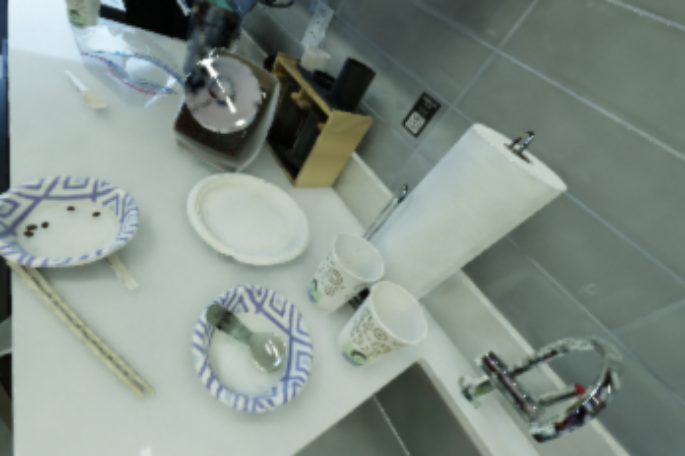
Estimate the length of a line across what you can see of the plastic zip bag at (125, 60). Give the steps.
Physical span: about 14.3 cm
Opposite edges: (104, 85), (148, 35)
Apparent span = sqrt((148 - 104)^2 + (85 - 35)^2) = 67 px
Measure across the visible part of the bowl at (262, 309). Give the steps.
Physical span: about 14.7 cm
Opposite edges: (252, 285), (252, 412)
Apparent span = 412 - 285 = 127 px
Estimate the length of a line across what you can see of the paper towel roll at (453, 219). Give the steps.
Physical span: about 12.6 cm
Opposite edges: (423, 179), (478, 253)
Apparent span = sqrt((478 - 423)^2 + (253 - 179)^2) = 92 px
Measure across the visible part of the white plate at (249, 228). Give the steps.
Physical span: about 22.3 cm
Opposite edges: (189, 192), (306, 244)
Apparent span = sqrt((306 - 189)^2 + (244 - 192)^2) = 128 px
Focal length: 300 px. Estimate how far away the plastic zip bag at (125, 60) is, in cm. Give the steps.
Depth = focal length * physical span / apparent span = 300 * 14.3 / 67 = 64.0 cm
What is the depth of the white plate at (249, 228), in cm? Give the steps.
Depth = focal length * physical span / apparent span = 300 * 22.3 / 128 = 52.3 cm
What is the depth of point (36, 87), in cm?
55.5
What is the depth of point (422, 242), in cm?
42.4
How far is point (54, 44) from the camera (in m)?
0.68
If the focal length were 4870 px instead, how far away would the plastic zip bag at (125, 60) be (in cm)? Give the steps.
Depth = focal length * physical span / apparent span = 4870 * 14.3 / 67 = 1039.4 cm
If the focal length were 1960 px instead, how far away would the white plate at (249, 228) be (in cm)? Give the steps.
Depth = focal length * physical span / apparent span = 1960 * 22.3 / 128 = 341.5 cm
